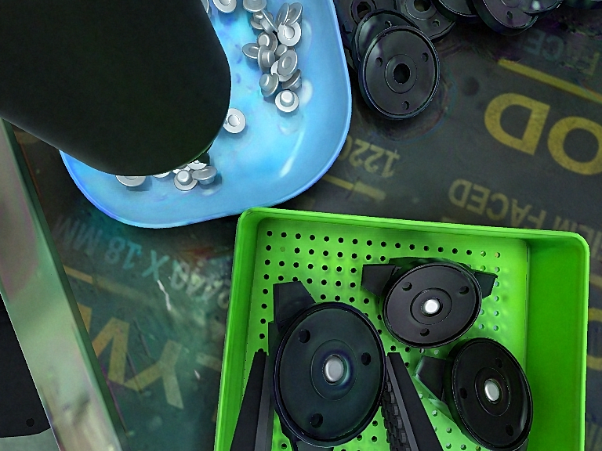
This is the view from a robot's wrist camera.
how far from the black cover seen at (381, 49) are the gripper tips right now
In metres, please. around 0.151 m
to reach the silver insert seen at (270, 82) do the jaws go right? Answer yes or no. no
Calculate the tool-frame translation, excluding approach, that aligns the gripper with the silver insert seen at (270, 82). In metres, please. left: 0.026 m, up: 0.102 m
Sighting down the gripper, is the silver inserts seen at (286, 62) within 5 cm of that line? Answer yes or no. no
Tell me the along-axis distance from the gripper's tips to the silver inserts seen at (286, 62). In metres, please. around 0.094 m
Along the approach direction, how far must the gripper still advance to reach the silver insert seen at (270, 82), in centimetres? around 9.2 cm
